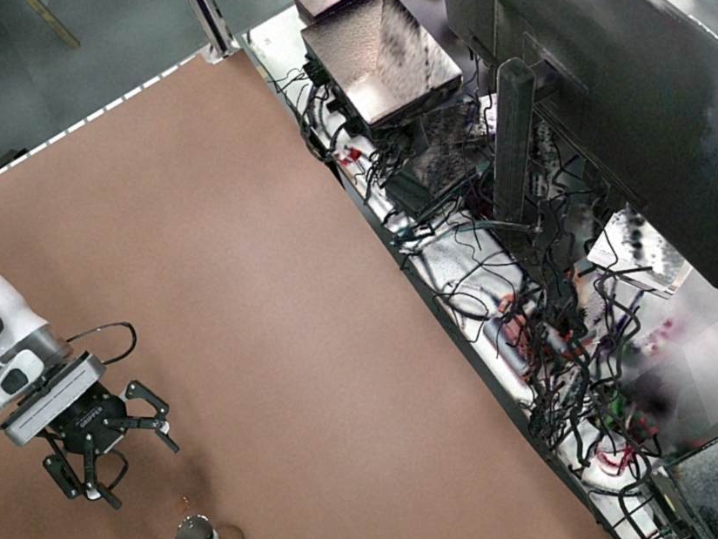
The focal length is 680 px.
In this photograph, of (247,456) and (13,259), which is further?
(13,259)

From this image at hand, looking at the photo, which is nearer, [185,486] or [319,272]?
[185,486]

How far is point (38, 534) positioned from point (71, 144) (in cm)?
66.7

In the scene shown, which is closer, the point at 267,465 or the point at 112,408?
the point at 112,408

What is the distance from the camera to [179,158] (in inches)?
46.79

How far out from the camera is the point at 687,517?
28.81 inches

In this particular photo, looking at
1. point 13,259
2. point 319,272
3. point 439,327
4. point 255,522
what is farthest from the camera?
point 13,259

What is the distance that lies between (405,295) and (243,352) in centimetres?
25.6

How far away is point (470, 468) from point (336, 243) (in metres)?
0.395

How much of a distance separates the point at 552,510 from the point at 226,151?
2.517 ft

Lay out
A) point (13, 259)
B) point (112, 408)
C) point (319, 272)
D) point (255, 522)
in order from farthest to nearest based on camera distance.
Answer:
point (13, 259) → point (319, 272) → point (255, 522) → point (112, 408)

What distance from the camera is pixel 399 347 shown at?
3.194 ft

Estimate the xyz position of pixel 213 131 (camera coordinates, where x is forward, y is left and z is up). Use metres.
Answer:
(1.201, 0.256, 0.242)

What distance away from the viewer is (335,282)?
3.397ft

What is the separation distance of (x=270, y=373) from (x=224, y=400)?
0.075m

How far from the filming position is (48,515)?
3.156ft

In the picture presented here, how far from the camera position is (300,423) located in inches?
37.52

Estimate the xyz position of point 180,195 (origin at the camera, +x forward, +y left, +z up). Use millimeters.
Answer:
(1155, 301, 125)

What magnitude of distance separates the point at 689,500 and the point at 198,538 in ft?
1.879

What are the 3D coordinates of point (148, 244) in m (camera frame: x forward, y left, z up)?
(1.125, 0.346, 0.041)

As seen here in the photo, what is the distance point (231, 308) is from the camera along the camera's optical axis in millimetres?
1048

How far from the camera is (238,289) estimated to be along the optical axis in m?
1.060

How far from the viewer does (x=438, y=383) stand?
3.088 feet
